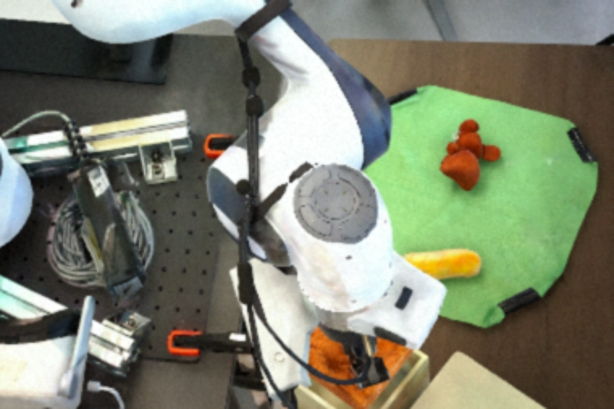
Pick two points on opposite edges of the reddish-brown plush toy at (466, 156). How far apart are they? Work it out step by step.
Actual size ≈ 6.3 cm
Endpoints: (449, 177), (481, 139)
Apparent size = √((481 - 449)² + (177 - 139)²) = 50 px
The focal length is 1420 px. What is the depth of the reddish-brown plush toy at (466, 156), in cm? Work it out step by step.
Depth = focal length × actual size / apparent size = 1420 × 6.3 / 50 = 178.9 cm
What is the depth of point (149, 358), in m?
1.676
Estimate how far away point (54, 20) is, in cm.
284.9
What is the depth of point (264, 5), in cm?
120.3
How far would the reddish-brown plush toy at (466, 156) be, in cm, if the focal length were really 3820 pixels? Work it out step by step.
Depth = focal length × actual size / apparent size = 3820 × 6.3 / 50 = 481.3 cm
